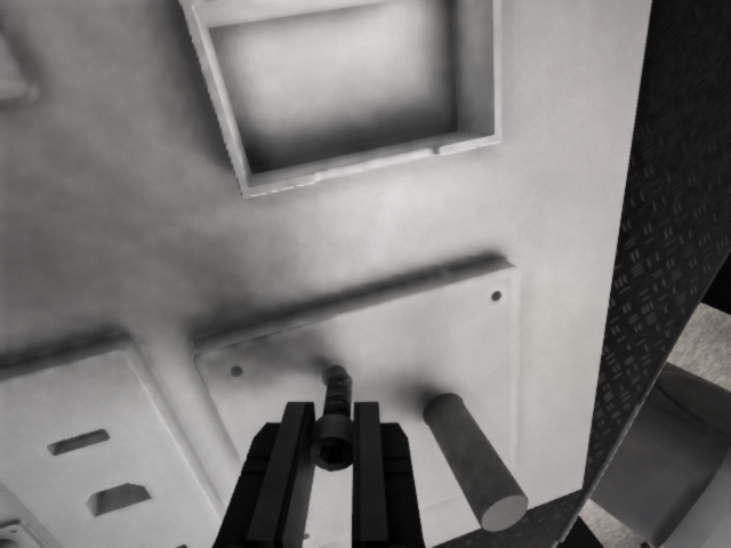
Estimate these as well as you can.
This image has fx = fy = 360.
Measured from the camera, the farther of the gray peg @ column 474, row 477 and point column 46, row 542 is point column 46, row 542.
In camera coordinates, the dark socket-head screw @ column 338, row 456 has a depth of 9.8 cm.
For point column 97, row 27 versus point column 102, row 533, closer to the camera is point column 97, row 27.
